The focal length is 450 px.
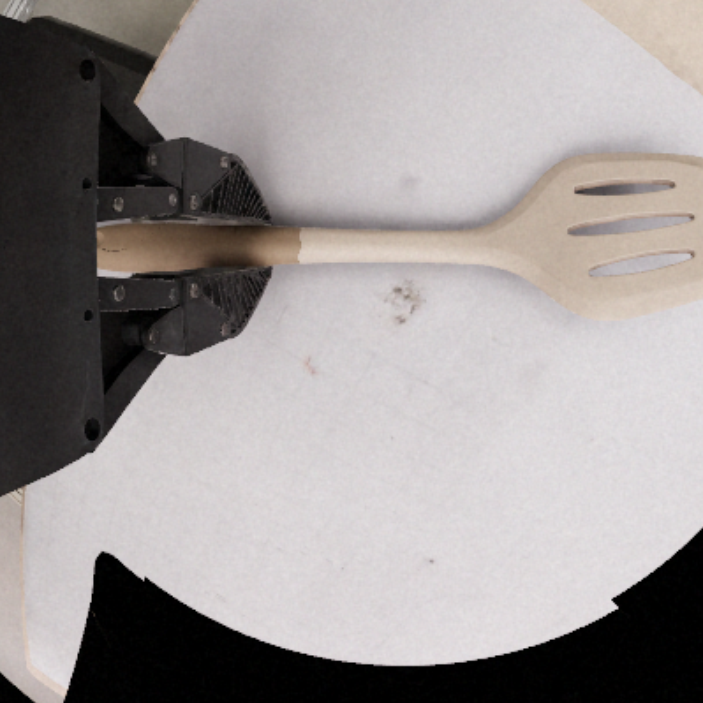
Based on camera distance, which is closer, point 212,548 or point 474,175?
point 474,175

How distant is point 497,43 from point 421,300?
0.420 feet

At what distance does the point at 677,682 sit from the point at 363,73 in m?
0.216

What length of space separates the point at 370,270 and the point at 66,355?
0.489 ft

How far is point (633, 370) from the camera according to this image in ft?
0.667

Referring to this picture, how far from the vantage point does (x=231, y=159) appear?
150mm

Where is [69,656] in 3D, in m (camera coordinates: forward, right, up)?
(0.346, -0.305, -0.334)

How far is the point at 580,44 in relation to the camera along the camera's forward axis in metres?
0.160

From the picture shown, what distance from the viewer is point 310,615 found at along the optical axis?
27.1 cm

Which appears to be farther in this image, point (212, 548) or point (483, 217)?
point (212, 548)

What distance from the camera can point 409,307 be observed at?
20.5cm

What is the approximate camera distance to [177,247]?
0.603 ft

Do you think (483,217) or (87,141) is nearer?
(87,141)

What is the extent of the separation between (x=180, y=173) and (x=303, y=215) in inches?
3.28

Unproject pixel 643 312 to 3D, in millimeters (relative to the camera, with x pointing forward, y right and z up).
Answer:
(151, 114, 12)

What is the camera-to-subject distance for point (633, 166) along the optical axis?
0.515 ft

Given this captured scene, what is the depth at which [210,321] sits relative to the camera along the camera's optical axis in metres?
0.148
